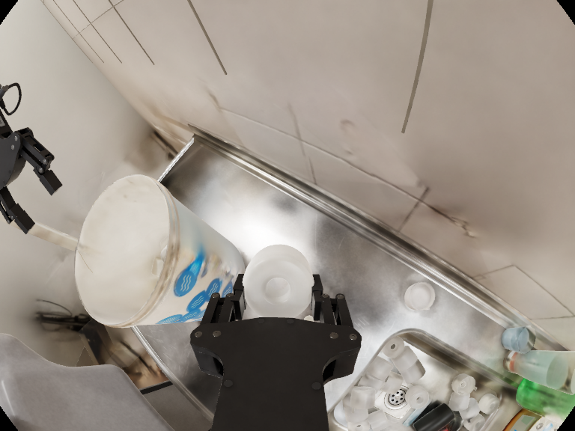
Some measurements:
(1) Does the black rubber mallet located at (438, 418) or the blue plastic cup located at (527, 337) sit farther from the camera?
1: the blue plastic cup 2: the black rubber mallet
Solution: 2: the black rubber mallet
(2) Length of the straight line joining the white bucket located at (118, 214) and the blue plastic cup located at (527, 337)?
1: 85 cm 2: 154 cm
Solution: 1: 85 cm
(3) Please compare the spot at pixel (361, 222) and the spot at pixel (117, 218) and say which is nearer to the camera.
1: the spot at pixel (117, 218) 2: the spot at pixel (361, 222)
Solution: 1: the spot at pixel (117, 218)
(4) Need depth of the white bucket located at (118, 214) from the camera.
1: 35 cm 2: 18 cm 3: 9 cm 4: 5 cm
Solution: 1: 35 cm
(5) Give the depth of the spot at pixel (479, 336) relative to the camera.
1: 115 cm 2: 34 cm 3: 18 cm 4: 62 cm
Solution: 2: 34 cm
